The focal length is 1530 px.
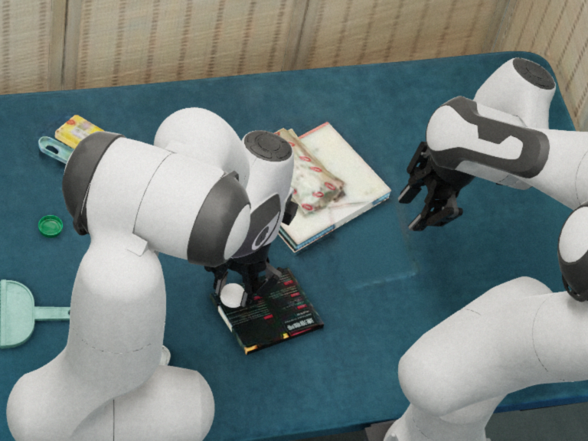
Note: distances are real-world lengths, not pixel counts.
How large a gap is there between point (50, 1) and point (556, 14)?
3.139ft

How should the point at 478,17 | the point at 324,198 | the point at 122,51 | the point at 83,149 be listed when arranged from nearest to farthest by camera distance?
the point at 83,149 < the point at 324,198 < the point at 122,51 < the point at 478,17

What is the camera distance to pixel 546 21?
2.94m

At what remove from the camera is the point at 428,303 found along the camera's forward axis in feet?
8.13

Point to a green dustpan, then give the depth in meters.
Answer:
(66,151), 2.519 meters

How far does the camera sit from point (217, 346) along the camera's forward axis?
7.800 ft

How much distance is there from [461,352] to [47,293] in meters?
0.74

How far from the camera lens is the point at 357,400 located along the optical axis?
235.9 centimetres

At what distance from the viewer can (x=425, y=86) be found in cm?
273.7

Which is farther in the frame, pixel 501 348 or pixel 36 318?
pixel 36 318

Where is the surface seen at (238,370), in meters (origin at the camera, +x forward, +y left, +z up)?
(2.358, 0.085, -0.232)

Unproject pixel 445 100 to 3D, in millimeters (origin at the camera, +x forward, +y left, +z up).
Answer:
(2726, -269, 213)

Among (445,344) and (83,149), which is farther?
(445,344)

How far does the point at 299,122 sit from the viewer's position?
104.34 inches

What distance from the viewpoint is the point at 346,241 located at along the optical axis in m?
2.52

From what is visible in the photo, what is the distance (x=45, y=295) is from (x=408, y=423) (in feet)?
1.98

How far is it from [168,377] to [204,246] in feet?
0.91

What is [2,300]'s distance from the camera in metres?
2.36
